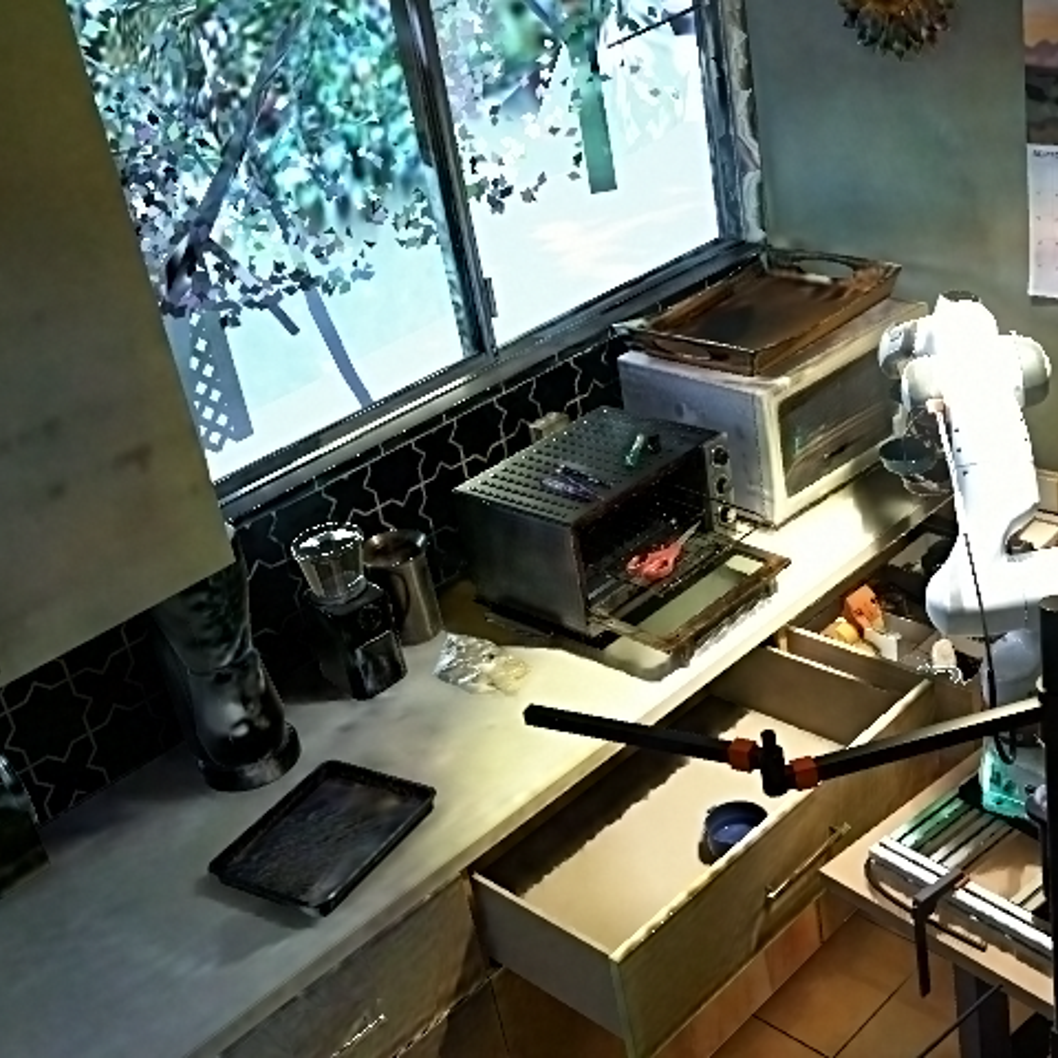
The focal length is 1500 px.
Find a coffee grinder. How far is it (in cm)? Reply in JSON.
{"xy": [342, 620], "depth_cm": 254.3}
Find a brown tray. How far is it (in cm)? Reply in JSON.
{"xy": [752, 331], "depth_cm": 305.1}
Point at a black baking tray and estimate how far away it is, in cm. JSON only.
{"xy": [336, 840], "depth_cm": 227.9}
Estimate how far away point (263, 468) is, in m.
2.65
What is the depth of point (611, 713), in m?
2.48
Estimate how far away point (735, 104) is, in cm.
334.4
